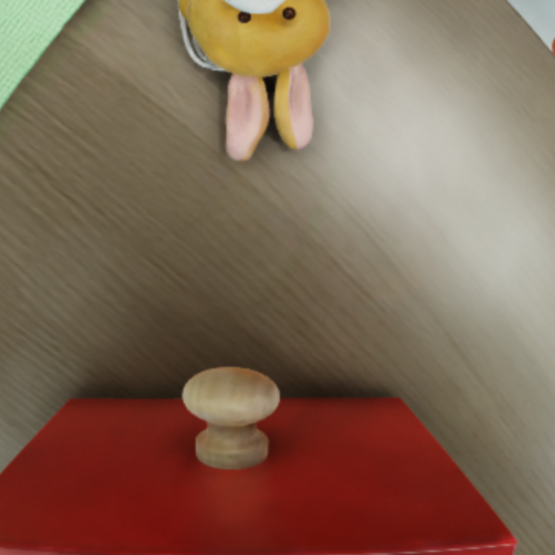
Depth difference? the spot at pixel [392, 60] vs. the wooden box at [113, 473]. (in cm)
about 4.3 cm
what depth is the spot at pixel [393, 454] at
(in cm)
about 12.7 cm
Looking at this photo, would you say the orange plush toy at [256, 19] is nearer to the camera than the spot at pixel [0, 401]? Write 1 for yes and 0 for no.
1
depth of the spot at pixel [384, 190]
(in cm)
about 16.3 cm
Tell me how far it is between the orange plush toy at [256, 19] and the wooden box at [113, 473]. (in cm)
about 11.8 cm
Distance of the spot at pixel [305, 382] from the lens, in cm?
about 17.3 cm
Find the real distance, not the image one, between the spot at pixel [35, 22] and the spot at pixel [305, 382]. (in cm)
about 14.7 cm
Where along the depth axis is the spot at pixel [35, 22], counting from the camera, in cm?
about 14.4 cm
